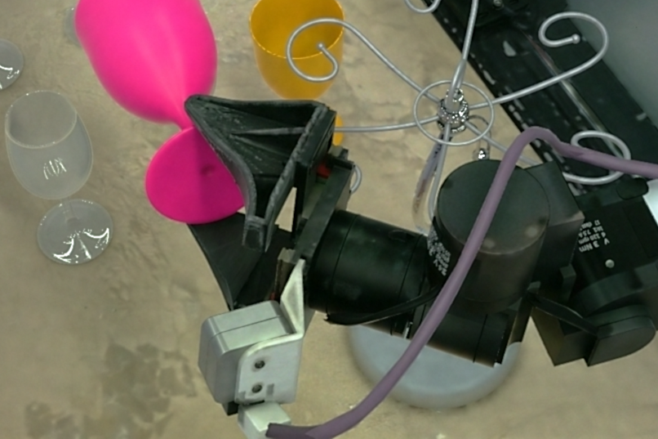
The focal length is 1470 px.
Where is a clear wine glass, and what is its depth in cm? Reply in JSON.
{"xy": [45, 172], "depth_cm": 121.2}
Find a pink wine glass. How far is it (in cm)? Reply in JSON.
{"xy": [146, 20], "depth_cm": 89.6}
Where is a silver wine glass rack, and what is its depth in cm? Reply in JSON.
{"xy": [446, 115], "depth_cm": 101.7}
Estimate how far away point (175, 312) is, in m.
1.303
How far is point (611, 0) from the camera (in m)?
1.497
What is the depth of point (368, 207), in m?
1.364
